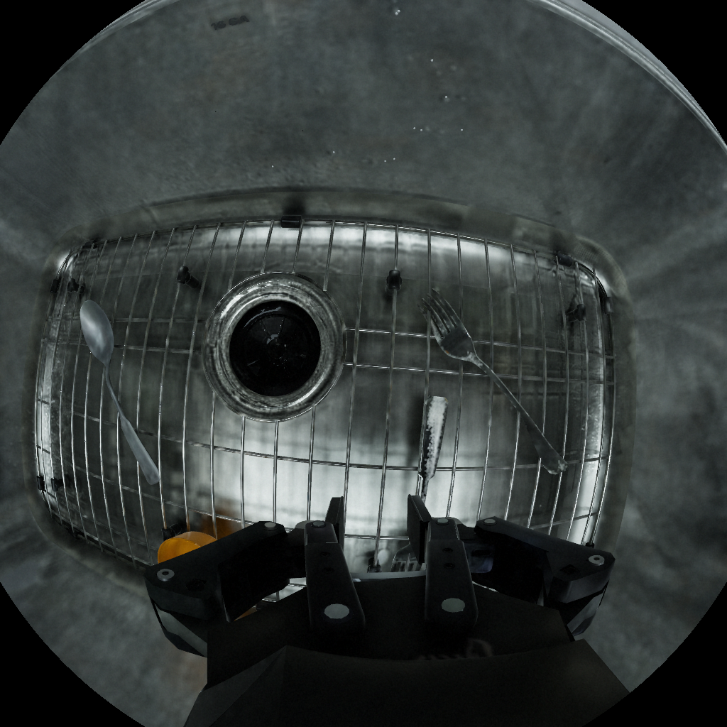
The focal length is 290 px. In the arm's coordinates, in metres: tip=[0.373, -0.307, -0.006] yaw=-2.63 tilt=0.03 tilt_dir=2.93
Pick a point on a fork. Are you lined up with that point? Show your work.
Fork: pixel (433, 446)
Spot straight below the gripper: (369, 471)
Error right in the picture ≈ 0.046 m
Error up in the picture ≈ 0.025 m
Picture right, in the arm's axes = (cos(yaw), sin(yaw)) = (cos(-2.63), sin(-2.63)) = (-0.872, -0.490)
Picture up, in the arm's axes = (-sin(yaw), cos(yaw)) = (0.490, -0.872)
Move = error right × picture right + error up × picture up = 0.046 × (-0.872, -0.490) + 0.025 × (0.490, -0.872) = (-0.028, -0.044) m
New position = tip + move = (0.373, -0.307) + (-0.028, -0.044) = (0.345, -0.351) m
Length of the move = √((-0.028)² + (-0.044)²) = 0.052 m
Lined up (within 0.02 m)? 0.052 ≥ 0.02, so no
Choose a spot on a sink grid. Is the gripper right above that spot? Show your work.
Sink grid: pixel (393, 283)
Spot straight below the gripper: (369, 471)
Error right in the picture ≈ 0.017 m
Error up in the picture ≈ 0.147 m
Picture right, in the arm's axes = (cos(yaw), sin(yaw)) = (cos(-2.63), sin(-2.63)) = (-0.872, -0.490)
Picture up, in the arm's axes = (-sin(yaw), cos(yaw)) = (0.490, -0.872)
Move = error right × picture right + error up × picture up = 0.017 × (-0.872, -0.490) + 0.147 × (0.490, -0.872) = (0.057, -0.137) m
New position = tip + move = (0.373, -0.307) + (0.057, -0.137) = (0.430, -0.444) m
Length of the move = √(0.057² + (-0.137)²) = 0.148 m
Lined up (within 0.02 m)? 0.148 ≥ 0.02, so no
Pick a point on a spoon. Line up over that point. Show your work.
Spoon: pixel (99, 341)
Spot straight below the gripper: (369, 471)
Error right in the picture ≈ -0.264 m
Error up in the picture ≈ 0.107 m
Picture right, in the arm's axes = (cos(yaw), sin(yaw)) = (cos(-2.63), sin(-2.63)) = (-0.872, -0.490)
Picture up, in the arm's axes = (-sin(yaw), cos(yaw)) = (0.490, -0.872)
Move = error right × picture right + error up × picture up = -0.264 × (-0.872, -0.490) + 0.107 × (0.490, -0.872) = (0.283, 0.036) m
New position = tip + move = (0.373, -0.307) + (0.283, 0.036) = (0.656, -0.271) m
Length of the move = √(0.283² + 0.036²) = 0.285 m
Lined up already (within 0.02 m)? 0.285 ≥ 0.02, so no
